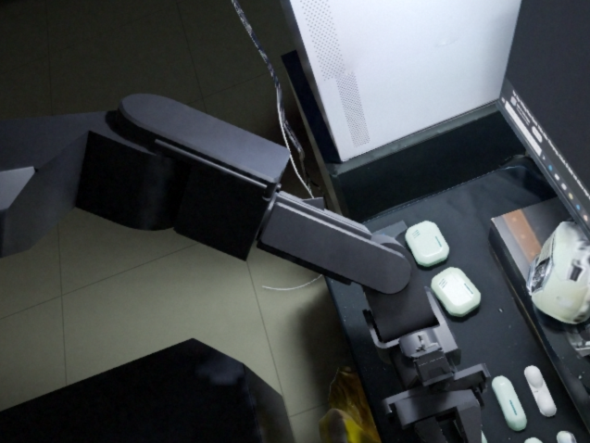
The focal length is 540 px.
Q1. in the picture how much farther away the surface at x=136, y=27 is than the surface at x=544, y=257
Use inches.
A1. 38.7 inches

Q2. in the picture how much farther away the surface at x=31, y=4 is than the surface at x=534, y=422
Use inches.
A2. 45.6 inches

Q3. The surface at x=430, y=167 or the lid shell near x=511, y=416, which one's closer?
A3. The lid shell near x=511, y=416

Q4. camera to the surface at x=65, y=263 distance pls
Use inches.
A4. 47.2 inches

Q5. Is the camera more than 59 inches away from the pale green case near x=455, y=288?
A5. No

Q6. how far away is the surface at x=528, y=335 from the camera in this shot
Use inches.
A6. 24.9 inches

